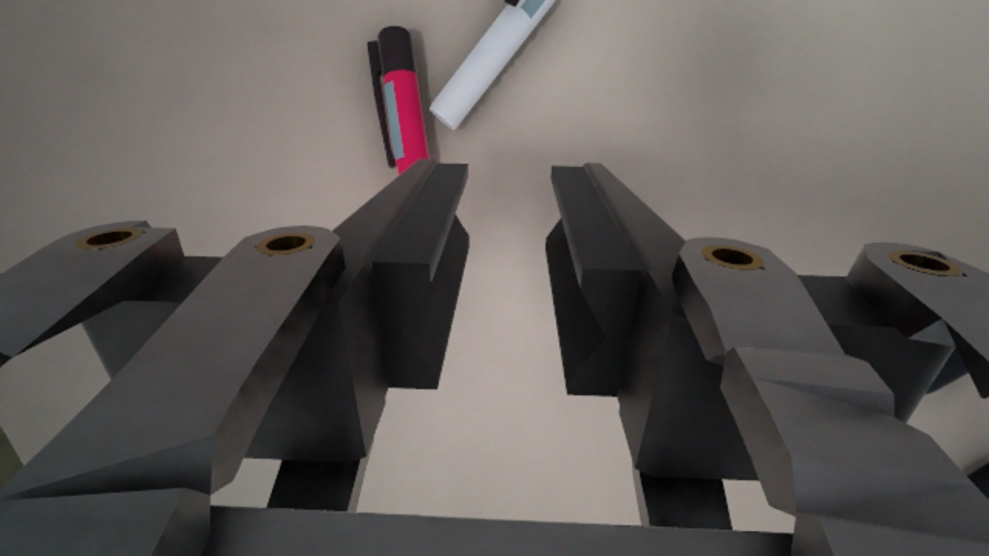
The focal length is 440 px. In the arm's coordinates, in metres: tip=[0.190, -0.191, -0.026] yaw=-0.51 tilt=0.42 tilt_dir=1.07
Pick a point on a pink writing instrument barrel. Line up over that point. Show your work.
Pink writing instrument barrel: at (413, 145)
Where the gripper would land: (508, 221)
Error right in the picture ≈ -0.031 m
Error up in the picture ≈ 0.023 m
Picture right, in the arm's axes = (cos(yaw), sin(yaw)) = (cos(-0.51), sin(-0.51)) = (0.873, -0.488)
Picture up, in the arm's axes = (-sin(yaw), cos(yaw)) = (0.488, 0.873)
Move = error right × picture right + error up × picture up = -0.031 × (0.873, -0.488) + 0.023 × (0.488, 0.873) = (-0.016, 0.035) m
New position = tip + move = (0.190, -0.191) + (-0.016, 0.035) = (0.174, -0.156) m
Distance to move = √((-0.016)² + 0.035²) = 0.038 m
Lined up already (within 0.02 m)? 0.038 ≥ 0.02, so no
